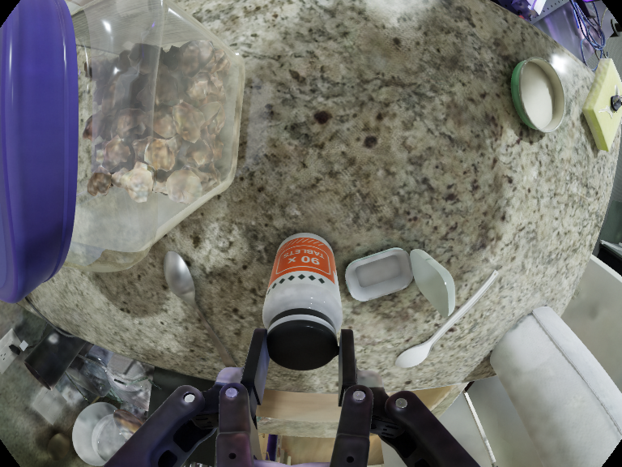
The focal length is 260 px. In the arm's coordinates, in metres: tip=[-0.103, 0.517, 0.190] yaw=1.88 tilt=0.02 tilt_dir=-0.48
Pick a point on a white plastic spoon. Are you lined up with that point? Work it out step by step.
White plastic spoon: pixel (411, 355)
Where the gripper would land: (306, 257)
Gap right in the image ≈ 0.124 m
Gap up in the image ≈ -0.131 m
Image right, in the arm's axes = (cos(yaw), sin(yaw)) = (cos(1.88), sin(1.88)) = (-0.304, 0.953)
Image up, in the arm's axes = (-sin(yaw), cos(yaw)) = (-0.953, -0.304)
Move = gap right · image right + gap up · image up = 0.124 · (-0.304, 0.953) + (-0.131) · (-0.953, -0.304) = (0.087, 0.158) m
New position = tip + move = (-0.103, 0.517) + (0.087, 0.158) = (-0.016, 0.675) m
Distance to move = √(0.087² + 0.158²) = 0.180 m
Lined up (within 0.02 m)? 0.180 ≥ 0.02, so no
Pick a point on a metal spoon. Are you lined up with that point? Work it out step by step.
Metal spoon: pixel (174, 267)
Where the gripper would land: (306, 257)
Gap right in the image ≈ -0.127 m
Gap up in the image ≈ -0.011 m
Image right, in the arm's axes = (cos(yaw), sin(yaw)) = (cos(1.88), sin(1.88)) = (-0.304, 0.953)
Image up, in the arm's axes = (-sin(yaw), cos(yaw)) = (-0.953, -0.304)
Move = gap right · image right + gap up · image up = -0.127 · (-0.304, 0.953) + (-0.011) · (-0.953, -0.304) = (0.049, -0.118) m
New position = tip + move = (-0.103, 0.517) + (0.049, -0.118) = (-0.054, 0.399) m
Distance to move = √(0.049² + (-0.118)²) = 0.128 m
Lined up (within 0.02 m)? 0.128 ≥ 0.02, so no
